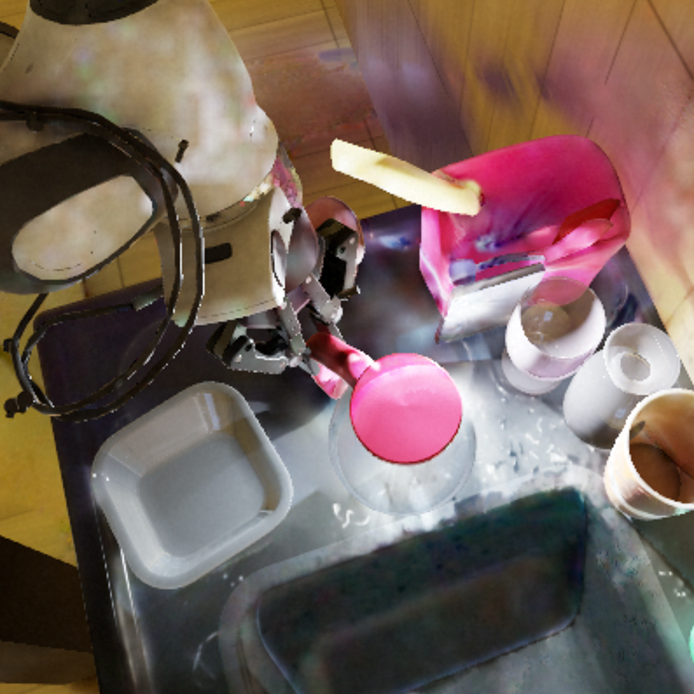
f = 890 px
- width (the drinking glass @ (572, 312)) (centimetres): 6.6
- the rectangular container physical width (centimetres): 12.8
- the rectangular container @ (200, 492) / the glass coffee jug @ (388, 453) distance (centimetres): 18.8
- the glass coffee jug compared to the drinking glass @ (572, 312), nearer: glass coffee jug
